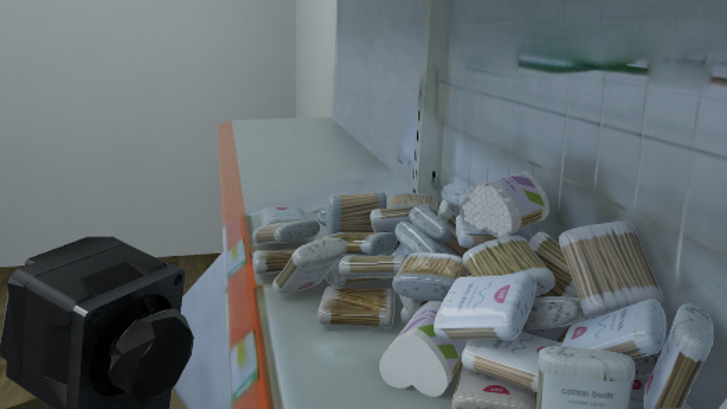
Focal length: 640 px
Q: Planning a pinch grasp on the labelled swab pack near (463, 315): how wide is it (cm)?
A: 7.6 cm.
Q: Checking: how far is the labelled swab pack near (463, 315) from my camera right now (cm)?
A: 52.5 cm.
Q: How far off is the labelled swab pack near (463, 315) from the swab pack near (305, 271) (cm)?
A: 21.8 cm.
